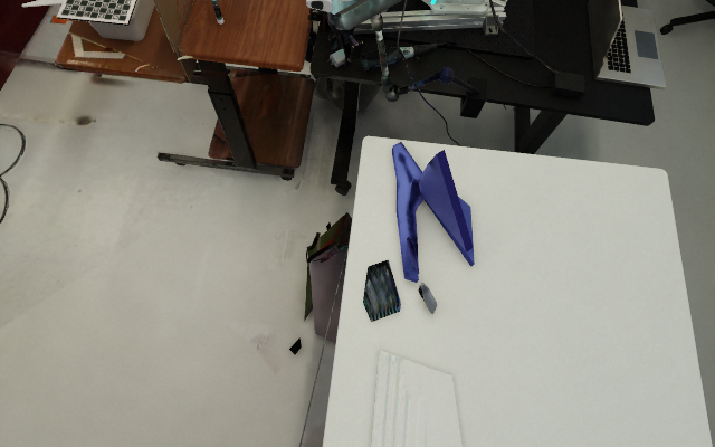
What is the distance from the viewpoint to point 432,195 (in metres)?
0.95

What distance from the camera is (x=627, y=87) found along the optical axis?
1296 mm

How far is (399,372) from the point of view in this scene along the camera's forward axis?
0.88 m

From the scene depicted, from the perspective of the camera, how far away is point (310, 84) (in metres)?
2.05

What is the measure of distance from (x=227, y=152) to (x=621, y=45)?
1493mm

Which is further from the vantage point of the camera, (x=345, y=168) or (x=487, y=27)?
(x=345, y=168)

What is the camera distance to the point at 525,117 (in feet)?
6.71

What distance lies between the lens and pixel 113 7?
4.153 ft

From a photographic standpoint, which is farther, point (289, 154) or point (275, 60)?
point (289, 154)

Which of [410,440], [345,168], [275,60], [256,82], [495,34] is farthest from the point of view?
[256,82]

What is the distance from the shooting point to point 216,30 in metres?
1.25

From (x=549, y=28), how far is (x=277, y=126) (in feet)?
3.71

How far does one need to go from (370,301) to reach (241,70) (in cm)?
153.7

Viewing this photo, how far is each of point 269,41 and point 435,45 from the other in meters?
0.47

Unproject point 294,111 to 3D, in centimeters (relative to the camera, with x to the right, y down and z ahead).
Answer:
(-28.6, -50.9, 198.9)

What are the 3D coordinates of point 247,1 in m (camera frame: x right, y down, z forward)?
(-0.326, -0.656, 1.299)

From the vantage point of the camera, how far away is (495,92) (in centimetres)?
125.7
